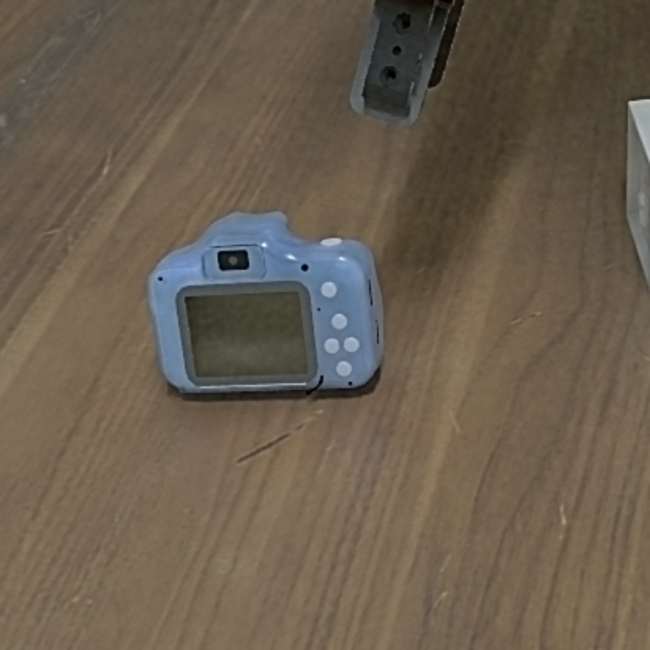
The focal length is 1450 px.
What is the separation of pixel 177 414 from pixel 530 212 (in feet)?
0.583

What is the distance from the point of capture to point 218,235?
0.508 m

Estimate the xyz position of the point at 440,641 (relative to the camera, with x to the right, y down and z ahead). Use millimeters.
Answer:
(35, 94, 429)

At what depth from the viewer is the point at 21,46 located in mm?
799

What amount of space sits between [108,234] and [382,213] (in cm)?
12.0

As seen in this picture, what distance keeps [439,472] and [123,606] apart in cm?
11.5

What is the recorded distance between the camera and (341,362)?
51.2 centimetres

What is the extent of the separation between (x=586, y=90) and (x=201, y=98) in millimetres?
187

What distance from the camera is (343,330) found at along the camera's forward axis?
508 millimetres

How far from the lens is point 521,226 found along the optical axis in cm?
59.9

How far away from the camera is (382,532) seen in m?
0.468

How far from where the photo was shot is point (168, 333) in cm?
52.0

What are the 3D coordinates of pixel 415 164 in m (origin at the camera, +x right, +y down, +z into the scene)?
(0.040, -0.070, 0.648)

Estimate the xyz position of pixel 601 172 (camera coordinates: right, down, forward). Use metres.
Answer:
(0.117, -0.064, 0.624)

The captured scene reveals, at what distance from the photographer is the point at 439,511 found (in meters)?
0.473

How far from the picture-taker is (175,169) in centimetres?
67.1
